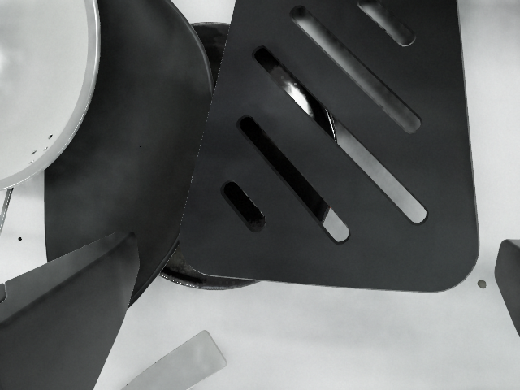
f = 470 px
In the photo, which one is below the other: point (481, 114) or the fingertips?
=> the fingertips
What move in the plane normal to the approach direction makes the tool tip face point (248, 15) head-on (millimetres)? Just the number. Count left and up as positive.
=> [+20, +53]
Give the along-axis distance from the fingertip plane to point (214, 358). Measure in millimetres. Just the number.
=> 38
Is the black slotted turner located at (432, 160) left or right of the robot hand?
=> right
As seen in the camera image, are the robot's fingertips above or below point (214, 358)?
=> above
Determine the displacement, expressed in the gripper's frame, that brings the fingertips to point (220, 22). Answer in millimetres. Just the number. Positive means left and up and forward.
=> [+30, +50, +69]
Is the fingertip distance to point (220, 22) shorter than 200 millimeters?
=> yes
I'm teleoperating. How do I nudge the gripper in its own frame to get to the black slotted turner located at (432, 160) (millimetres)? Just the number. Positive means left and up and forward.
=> [-30, +20, +15]
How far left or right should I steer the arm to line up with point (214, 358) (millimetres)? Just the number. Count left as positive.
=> +32
